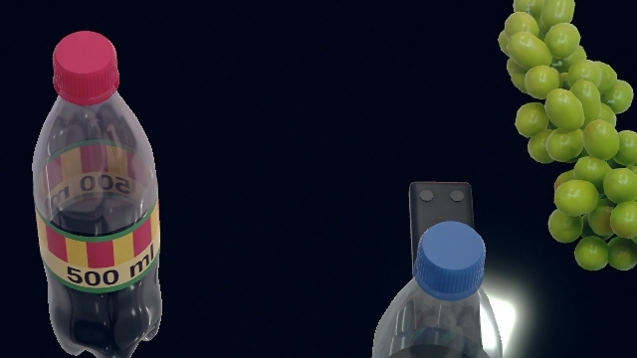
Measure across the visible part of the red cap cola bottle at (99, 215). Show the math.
Actual size ≈ 6.3 cm
Opposite edges: (36, 221), (159, 210)
Size in pixels = sqrt((159 - 36)^2 + (221 - 210)^2) = 123 px
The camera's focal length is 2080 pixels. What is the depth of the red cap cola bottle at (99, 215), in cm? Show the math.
Distance = focal length * actual size / size in pixels = 2080 * 6.3 / 123 = 106.5 cm
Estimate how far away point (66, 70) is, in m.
0.980
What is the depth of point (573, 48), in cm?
124.9
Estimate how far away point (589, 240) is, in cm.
119.3
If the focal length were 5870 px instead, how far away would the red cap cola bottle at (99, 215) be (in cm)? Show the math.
Distance = focal length * actual size / size in pixels = 5870 * 6.3 / 123 = 300.7 cm
